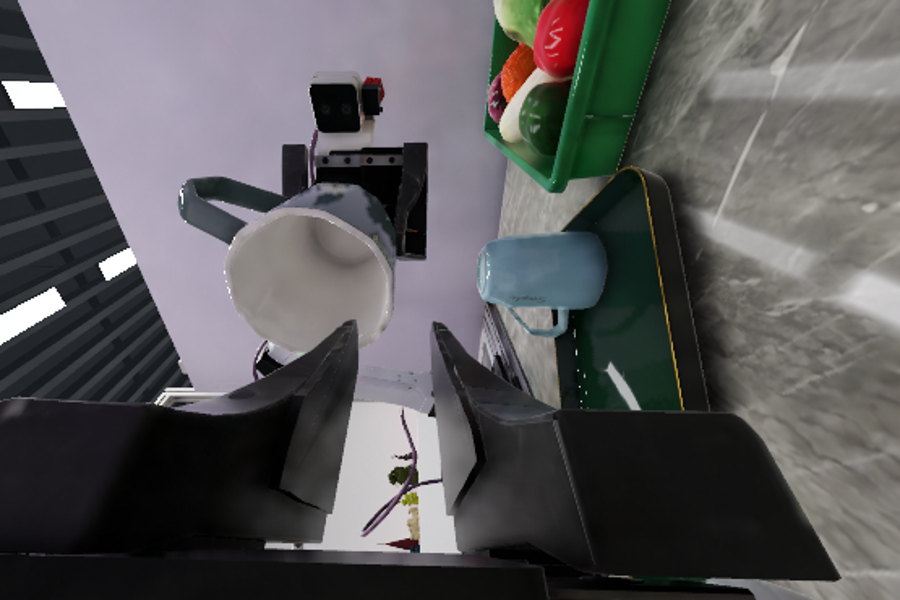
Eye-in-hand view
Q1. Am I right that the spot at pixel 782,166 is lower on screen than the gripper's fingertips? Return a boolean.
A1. False.

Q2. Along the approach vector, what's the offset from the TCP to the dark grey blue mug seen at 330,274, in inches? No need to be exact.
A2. Approximately 4 in.

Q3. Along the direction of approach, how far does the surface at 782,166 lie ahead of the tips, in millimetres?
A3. About 87 mm, forward only.

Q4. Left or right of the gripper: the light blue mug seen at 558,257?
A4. Hmm, right.

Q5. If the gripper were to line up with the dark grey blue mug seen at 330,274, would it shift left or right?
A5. The dark grey blue mug seen at 330,274? left.

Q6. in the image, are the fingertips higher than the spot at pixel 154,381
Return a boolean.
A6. True.

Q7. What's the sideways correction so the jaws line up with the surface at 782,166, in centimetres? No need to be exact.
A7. For the surface at 782,166: 20 cm to the right.

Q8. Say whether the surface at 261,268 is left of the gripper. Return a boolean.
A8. True

